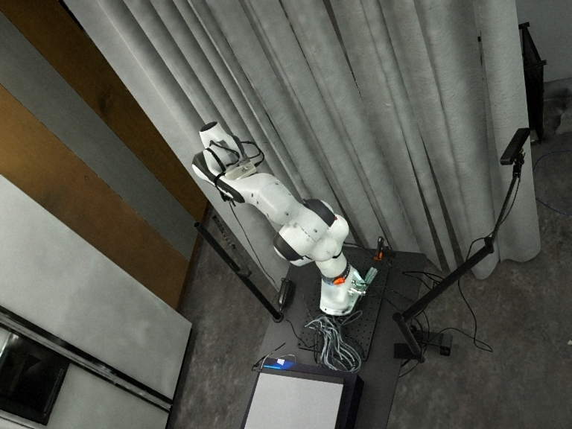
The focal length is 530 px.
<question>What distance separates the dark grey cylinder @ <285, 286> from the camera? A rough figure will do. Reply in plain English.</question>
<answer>The dark grey cylinder @ <285, 286> lies at roughly 2.3 meters from the camera.</answer>
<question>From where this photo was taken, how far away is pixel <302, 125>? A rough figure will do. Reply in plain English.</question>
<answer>Pixel <302, 125> sits 2.3 meters from the camera.</answer>
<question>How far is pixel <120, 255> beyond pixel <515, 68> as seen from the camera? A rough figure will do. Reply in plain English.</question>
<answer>The distance from the camera to pixel <120, 255> exceeds that to pixel <515, 68> by 1.2 meters.</answer>
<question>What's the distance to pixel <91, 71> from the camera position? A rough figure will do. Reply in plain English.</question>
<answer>From the viewpoint of this photo, pixel <91, 71> is 2.9 meters away.</answer>
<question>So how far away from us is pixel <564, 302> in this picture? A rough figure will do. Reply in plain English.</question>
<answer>The distance from the camera to pixel <564, 302> comes out to 2.7 meters.</answer>
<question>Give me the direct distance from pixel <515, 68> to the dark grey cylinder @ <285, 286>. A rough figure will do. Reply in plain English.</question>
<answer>The segment joining pixel <515, 68> and the dark grey cylinder @ <285, 286> has a length of 1.2 meters.</answer>
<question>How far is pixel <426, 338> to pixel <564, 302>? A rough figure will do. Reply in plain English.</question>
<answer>The vector from pixel <426, 338> to pixel <564, 302> has a length of 0.7 meters.</answer>
